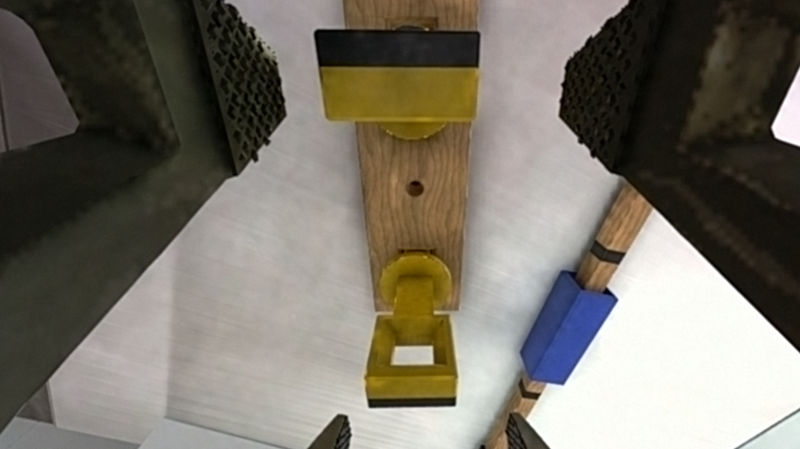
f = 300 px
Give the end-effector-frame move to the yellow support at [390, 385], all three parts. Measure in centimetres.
left 1.4 cm; up 1.0 cm; forward 0.9 cm
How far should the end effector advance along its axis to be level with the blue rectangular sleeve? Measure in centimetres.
10.5 cm
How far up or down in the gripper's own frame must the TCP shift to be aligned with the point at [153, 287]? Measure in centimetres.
down 2.9 cm
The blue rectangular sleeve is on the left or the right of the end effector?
right
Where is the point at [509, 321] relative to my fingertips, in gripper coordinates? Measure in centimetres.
right 7.1 cm; down 7.0 cm; forward 13.8 cm
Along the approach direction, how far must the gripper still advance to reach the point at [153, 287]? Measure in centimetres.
13.1 cm
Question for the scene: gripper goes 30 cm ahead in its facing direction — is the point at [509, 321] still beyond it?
no
